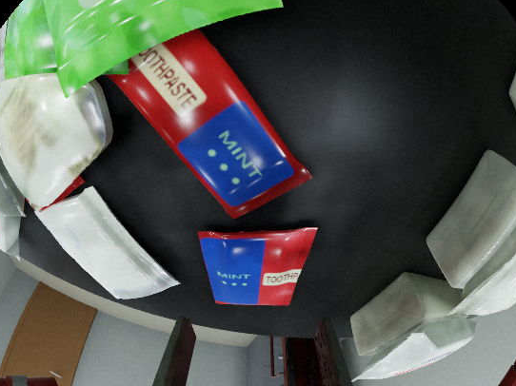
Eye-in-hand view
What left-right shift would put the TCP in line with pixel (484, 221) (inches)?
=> right by 5.5
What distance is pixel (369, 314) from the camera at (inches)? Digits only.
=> 7.0
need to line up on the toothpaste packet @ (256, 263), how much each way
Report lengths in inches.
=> right by 0.0, up by 0.7
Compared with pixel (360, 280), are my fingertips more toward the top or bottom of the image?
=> bottom
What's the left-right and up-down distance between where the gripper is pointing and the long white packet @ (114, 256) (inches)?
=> left by 3.9, up by 0.8
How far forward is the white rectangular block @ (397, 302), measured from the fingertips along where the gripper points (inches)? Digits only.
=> 1.4
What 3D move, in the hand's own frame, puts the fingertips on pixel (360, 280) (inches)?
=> right by 3.4, down by 0.7, forward by 2.2
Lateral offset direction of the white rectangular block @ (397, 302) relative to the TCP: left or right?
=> right
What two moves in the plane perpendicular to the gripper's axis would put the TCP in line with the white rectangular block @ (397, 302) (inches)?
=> right by 4.8, down by 1.3
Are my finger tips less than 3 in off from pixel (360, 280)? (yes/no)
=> no
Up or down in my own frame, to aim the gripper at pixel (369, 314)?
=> down
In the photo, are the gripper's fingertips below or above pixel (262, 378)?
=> above
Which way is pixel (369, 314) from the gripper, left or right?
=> right
